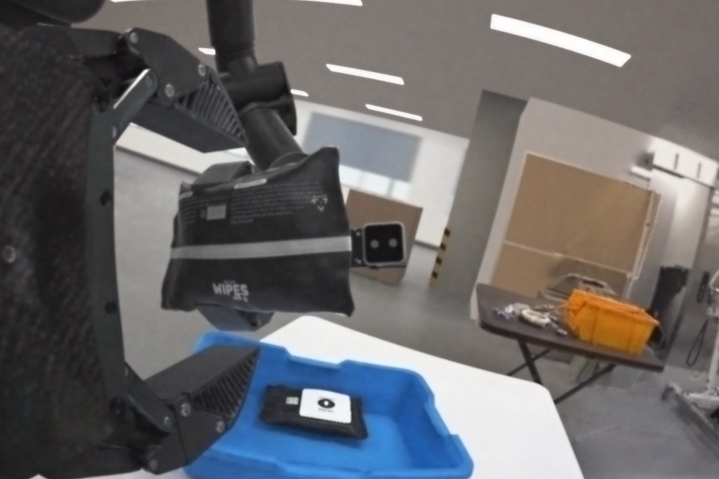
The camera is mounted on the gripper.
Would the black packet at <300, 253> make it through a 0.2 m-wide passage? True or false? true
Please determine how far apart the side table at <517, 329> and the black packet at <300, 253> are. Estimated: 1.21 m.
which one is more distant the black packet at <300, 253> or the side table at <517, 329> I'd go with the side table.
